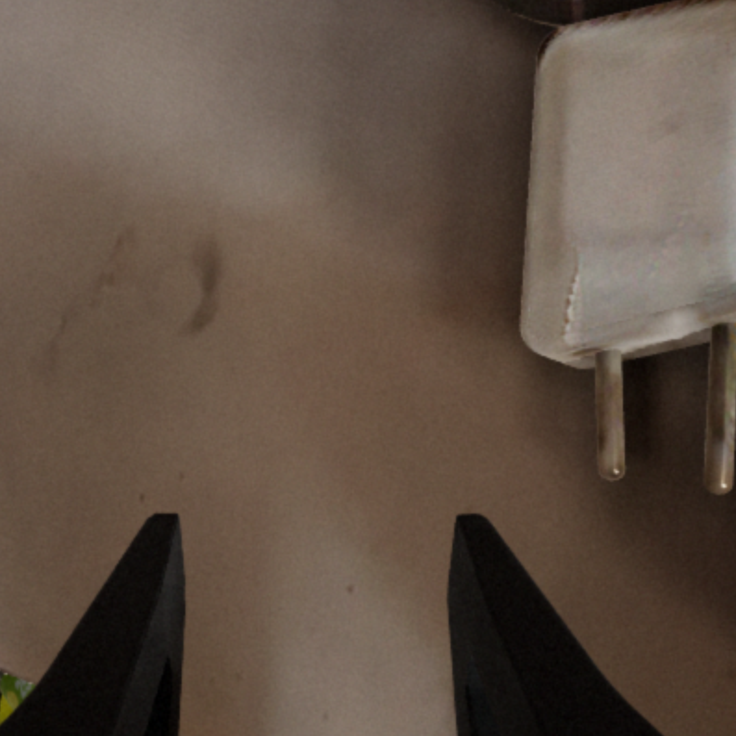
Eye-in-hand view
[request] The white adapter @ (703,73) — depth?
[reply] 18.7 centimeters
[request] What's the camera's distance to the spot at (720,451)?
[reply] 18.5 centimeters
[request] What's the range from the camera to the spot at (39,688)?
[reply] 9.1 centimeters
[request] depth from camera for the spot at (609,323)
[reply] 19.0 centimeters
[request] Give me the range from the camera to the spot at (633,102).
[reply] 19.3 centimeters
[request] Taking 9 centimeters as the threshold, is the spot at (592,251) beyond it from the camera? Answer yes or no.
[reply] Yes
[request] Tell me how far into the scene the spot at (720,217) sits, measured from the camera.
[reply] 18.3 centimeters
